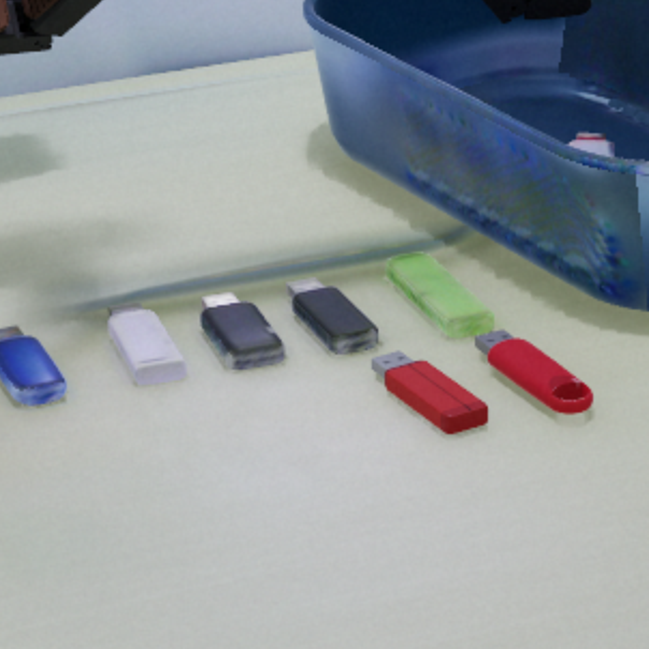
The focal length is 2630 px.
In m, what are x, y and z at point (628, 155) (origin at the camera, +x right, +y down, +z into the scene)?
(0.126, -0.070, 1.093)

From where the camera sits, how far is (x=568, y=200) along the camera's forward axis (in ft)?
3.118

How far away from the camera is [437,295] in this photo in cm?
96.1

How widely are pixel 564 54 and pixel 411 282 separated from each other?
235 millimetres

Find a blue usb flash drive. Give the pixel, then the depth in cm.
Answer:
(39, 375), 90.9 cm

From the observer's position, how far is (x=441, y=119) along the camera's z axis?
1006mm

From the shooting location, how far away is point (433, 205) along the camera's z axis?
1.048 m

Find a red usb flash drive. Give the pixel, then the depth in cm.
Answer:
[572,392], 89.5 cm

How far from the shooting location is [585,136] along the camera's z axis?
1.097 metres

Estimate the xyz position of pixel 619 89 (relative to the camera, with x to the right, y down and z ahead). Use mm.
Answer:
(129, -103, 1152)

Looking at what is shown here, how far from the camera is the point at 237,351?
923mm

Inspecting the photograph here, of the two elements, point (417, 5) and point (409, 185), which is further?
point (417, 5)

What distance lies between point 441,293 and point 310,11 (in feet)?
0.547

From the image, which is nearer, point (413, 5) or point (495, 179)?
point (495, 179)

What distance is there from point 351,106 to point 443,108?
0.077 metres

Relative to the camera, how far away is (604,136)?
109.7cm

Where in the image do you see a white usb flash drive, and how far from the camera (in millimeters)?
[125,332], 941 millimeters

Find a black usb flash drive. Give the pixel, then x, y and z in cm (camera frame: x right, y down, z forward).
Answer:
(347, 336), at (0.8, 0.4, 93.3)

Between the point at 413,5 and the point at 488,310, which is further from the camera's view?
the point at 413,5

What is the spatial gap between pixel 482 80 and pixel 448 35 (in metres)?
0.029

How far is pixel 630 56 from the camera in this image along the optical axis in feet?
3.758
